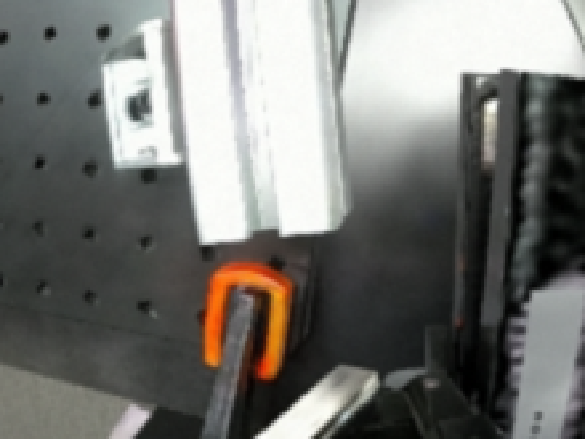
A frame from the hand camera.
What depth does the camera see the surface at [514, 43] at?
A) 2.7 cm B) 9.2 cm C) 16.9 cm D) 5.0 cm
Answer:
C
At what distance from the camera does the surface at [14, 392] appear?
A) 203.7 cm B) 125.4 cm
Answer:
B
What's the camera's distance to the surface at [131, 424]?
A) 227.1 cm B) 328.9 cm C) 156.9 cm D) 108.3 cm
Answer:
D
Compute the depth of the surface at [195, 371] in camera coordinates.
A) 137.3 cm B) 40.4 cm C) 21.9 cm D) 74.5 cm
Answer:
C
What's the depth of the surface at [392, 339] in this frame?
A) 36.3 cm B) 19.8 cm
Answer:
B
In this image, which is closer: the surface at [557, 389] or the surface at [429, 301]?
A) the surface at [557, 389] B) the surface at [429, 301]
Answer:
A
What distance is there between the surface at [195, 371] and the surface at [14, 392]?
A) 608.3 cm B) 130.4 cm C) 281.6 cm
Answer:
B
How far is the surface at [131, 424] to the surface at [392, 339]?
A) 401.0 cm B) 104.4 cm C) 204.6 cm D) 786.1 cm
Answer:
B
